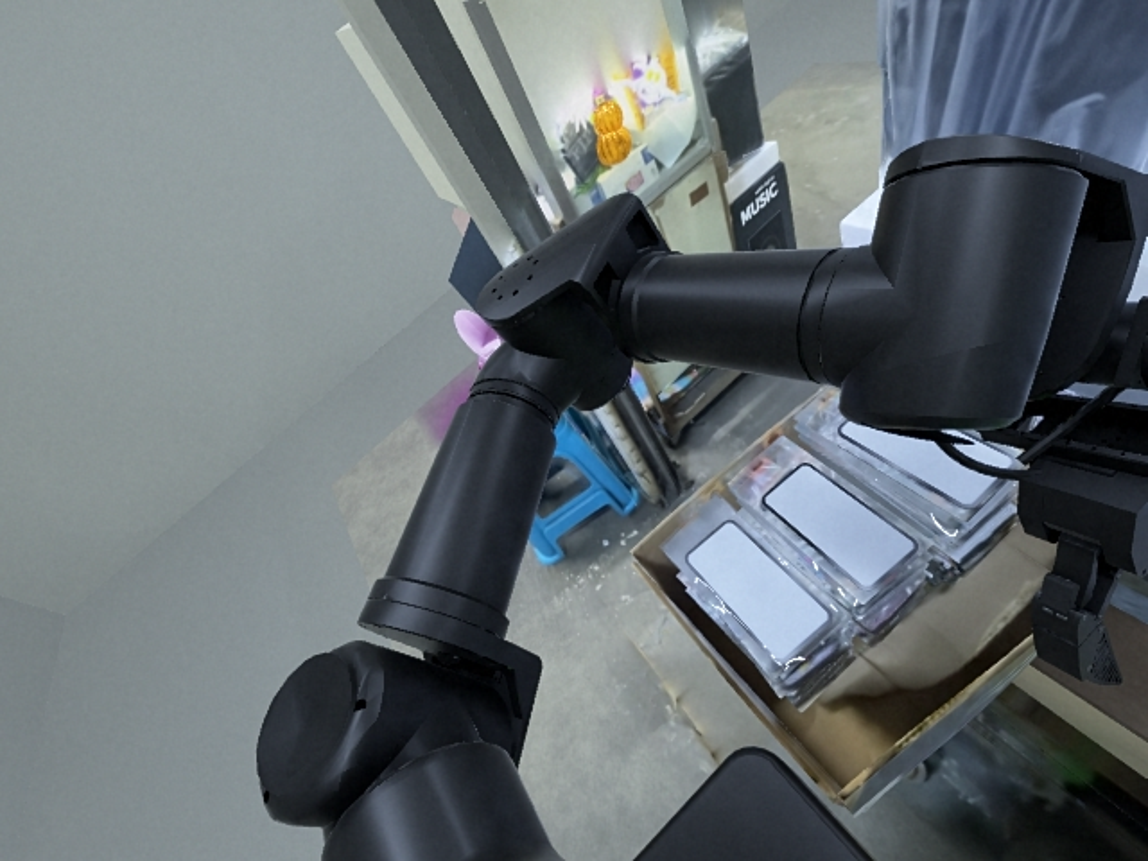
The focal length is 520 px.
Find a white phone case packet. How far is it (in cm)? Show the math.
Position in the image: (800, 614)
Opposite edges: (690, 516), (815, 649)
Apparent size = sqrt((815 - 690)^2 + (649 - 516)^2) = 183 px
Actual size: about 19.9 cm
Depth = focal length * actual size / apparent size = 520 * 19.9 / 183 = 56.5 cm
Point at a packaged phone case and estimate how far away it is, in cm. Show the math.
Position in the image: (786, 483)
Opposite edges: (760, 453), (898, 573)
Apparent size = sqrt((898 - 760)^2 + (573 - 453)^2) = 183 px
Actual size: about 20.5 cm
Depth = focal length * actual size / apparent size = 520 * 20.5 / 183 = 58.3 cm
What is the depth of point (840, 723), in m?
0.628
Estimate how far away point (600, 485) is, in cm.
162.9
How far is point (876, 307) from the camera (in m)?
0.241
